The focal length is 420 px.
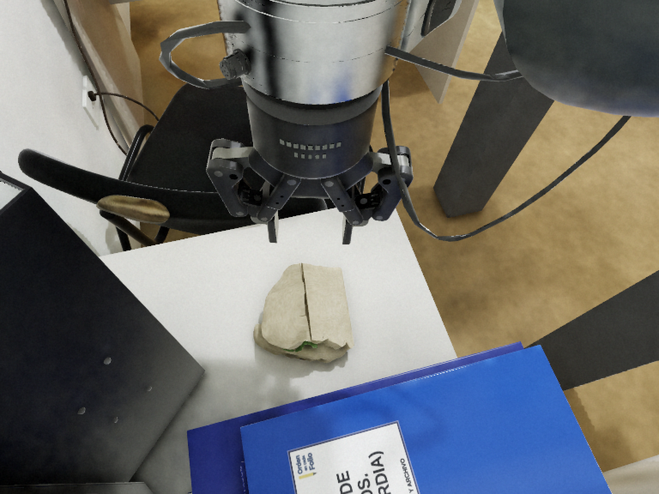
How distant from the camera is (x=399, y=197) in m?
0.305

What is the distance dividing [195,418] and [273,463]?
0.489 feet

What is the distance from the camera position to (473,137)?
1.170 metres

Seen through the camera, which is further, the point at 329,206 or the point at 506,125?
the point at 506,125

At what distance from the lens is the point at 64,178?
1.827 feet

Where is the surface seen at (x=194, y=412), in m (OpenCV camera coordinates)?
(-0.146, 0.180, 0.456)

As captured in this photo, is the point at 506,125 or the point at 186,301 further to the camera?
the point at 506,125

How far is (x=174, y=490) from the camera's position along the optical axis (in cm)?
42.1

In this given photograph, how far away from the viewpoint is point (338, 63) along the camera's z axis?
17.6 centimetres

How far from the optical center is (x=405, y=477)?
1.123 ft

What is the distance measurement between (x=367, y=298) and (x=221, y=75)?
4.882ft

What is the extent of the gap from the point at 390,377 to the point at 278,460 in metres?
0.131

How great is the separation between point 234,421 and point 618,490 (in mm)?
882

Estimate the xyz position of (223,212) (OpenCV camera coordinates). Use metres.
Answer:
(-0.138, -0.045, 0.549)

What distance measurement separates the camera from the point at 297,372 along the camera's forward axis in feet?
1.579

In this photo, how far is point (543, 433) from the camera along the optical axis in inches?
14.31

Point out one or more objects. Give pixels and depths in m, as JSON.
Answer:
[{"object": "black power cord", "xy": [93, 99], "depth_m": 1.099}, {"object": "beige cloth", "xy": [307, 305], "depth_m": 0.465}]

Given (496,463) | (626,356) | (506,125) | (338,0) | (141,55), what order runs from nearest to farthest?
1. (338,0)
2. (496,463)
3. (626,356)
4. (506,125)
5. (141,55)
